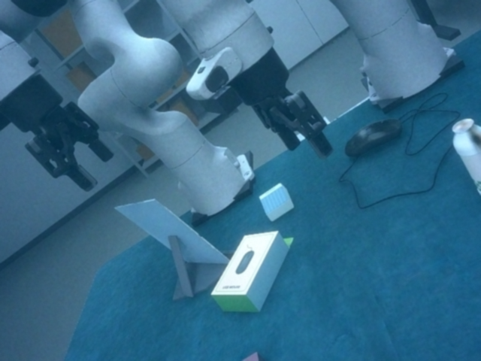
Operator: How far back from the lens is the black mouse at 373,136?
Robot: about 0.794 meters
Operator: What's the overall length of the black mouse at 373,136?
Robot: about 0.113 meters
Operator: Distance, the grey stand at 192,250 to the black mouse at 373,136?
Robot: about 0.405 meters
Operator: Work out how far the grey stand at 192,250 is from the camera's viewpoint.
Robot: about 0.847 meters
